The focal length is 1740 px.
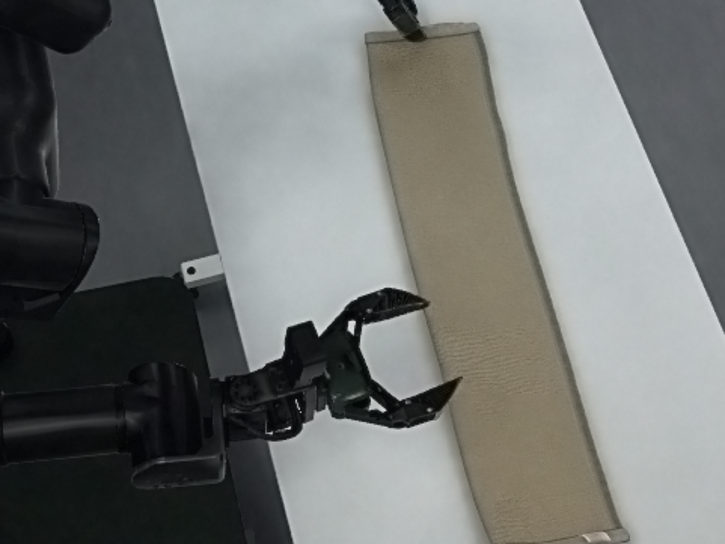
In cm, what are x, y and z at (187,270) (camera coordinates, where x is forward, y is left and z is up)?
(307.9, 30.8, 0.3)

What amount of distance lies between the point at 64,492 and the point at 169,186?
0.84 metres

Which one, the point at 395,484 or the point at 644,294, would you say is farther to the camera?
the point at 644,294

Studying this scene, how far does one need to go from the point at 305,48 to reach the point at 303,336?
73.1 cm

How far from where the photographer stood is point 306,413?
1929 millimetres

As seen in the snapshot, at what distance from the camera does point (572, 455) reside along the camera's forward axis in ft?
6.93

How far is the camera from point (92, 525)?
255.6cm

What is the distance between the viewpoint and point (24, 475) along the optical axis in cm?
259.2

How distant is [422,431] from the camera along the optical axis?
2.13m

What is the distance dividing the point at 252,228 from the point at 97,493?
544 mm

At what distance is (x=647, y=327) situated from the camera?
2217mm

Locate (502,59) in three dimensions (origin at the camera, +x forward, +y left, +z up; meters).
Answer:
(2.434, -0.197, 0.298)

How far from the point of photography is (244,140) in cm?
235.1

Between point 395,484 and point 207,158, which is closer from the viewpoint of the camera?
point 395,484

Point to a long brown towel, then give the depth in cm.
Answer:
(440, 122), 236.5 cm

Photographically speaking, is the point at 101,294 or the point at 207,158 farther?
the point at 101,294

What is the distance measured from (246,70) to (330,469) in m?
0.61

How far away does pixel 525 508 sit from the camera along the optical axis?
2.07 m
